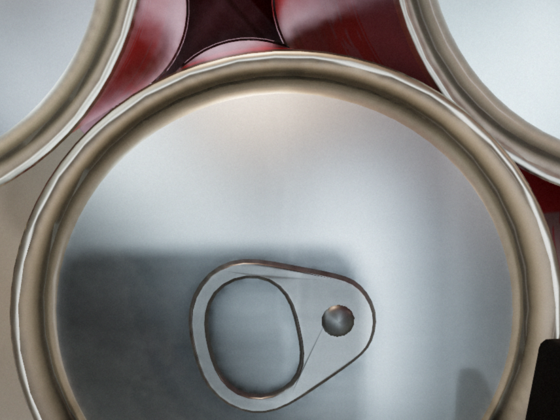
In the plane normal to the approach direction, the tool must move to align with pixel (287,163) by 2.1 centimetres right and 1.2 centimetres up.
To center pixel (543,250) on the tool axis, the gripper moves 5.8 centimetres right and 0.1 centimetres up.
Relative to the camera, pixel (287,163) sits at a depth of 11.1 centimetres.
